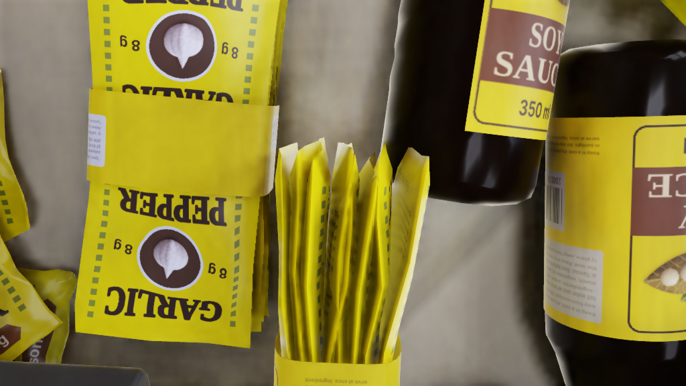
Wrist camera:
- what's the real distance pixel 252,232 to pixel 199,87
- 56 millimeters
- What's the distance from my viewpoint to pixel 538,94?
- 199 millimeters
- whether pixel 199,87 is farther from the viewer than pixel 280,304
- yes
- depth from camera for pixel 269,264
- 263 millimeters
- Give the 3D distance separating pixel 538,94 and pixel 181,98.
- 122 millimeters
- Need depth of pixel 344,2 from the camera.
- 247 millimeters
